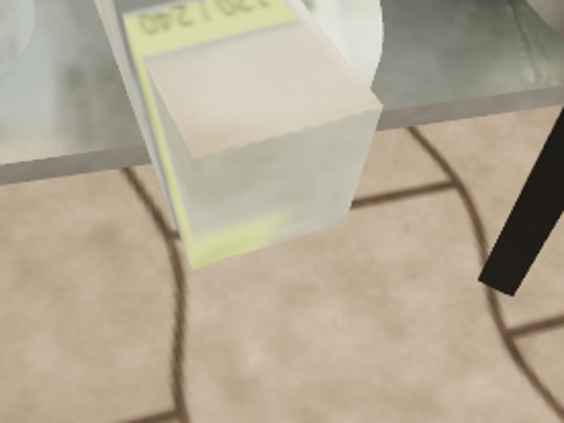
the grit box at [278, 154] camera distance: 0.244 metres
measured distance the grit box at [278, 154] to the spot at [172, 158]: 0.034 metres
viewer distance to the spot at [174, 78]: 0.252 metres
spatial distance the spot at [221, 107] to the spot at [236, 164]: 0.016 metres
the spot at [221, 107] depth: 0.244 metres
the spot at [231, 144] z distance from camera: 0.233 metres
